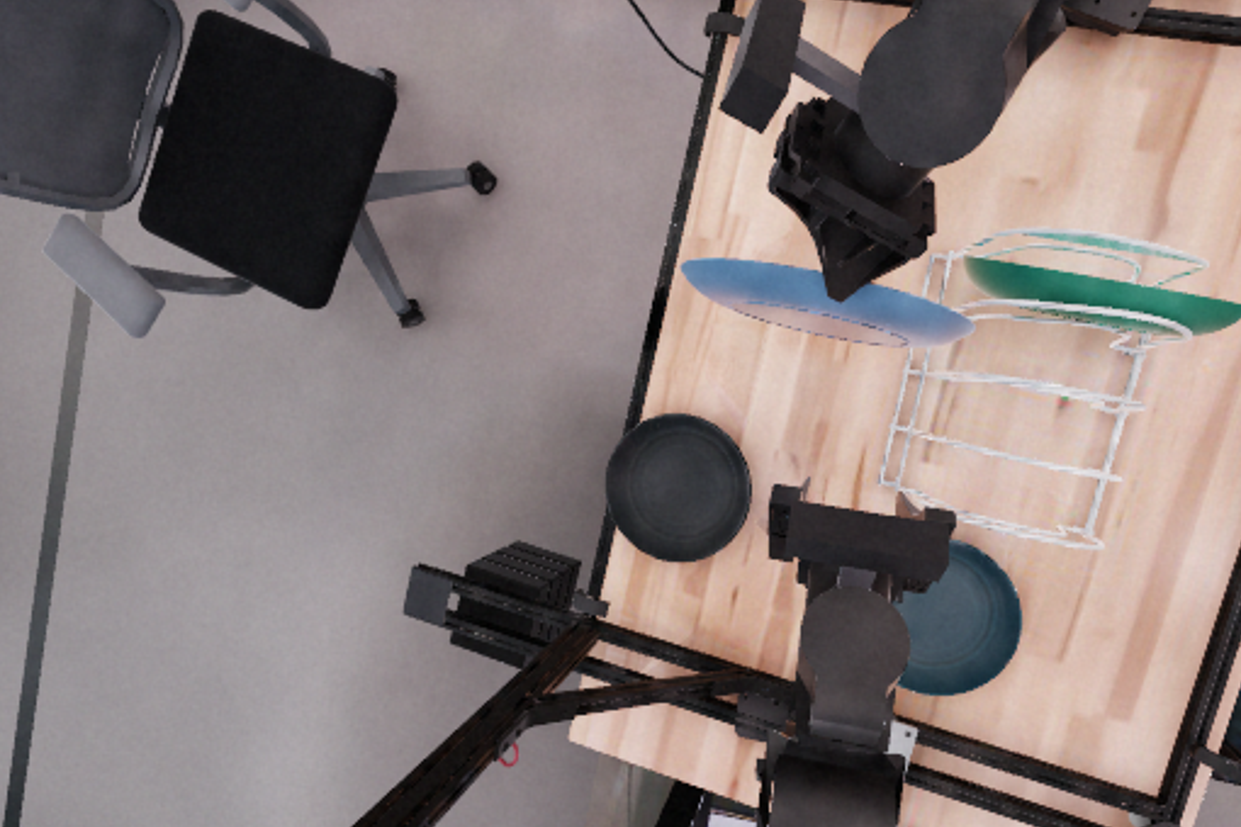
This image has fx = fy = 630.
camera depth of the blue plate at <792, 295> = 47.4 cm
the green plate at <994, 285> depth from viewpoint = 60.0 cm
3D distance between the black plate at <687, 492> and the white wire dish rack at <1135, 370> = 53.8 cm
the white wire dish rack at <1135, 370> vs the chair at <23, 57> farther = The chair
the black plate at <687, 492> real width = 19.3 cm
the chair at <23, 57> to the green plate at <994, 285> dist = 165.3 cm
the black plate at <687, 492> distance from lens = 84.1 cm
